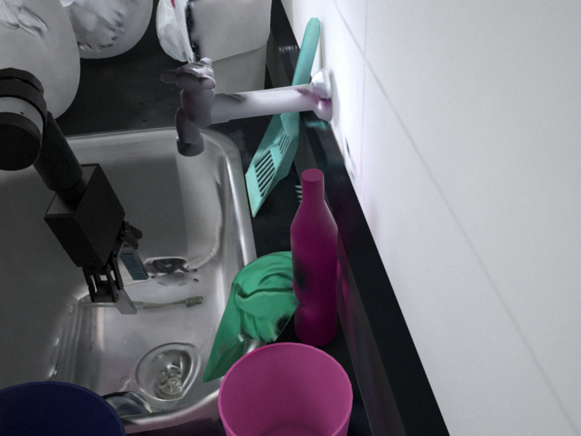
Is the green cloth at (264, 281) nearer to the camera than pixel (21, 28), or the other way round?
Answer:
The green cloth at (264, 281).
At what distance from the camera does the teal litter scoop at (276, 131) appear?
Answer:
809 mm.
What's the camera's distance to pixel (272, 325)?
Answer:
583 mm.
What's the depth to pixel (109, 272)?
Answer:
839 mm.
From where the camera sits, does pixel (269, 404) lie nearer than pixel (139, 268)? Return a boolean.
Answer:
True
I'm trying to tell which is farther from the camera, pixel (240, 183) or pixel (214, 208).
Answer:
Pixel (214, 208).
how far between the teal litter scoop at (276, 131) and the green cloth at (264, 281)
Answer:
249 mm.
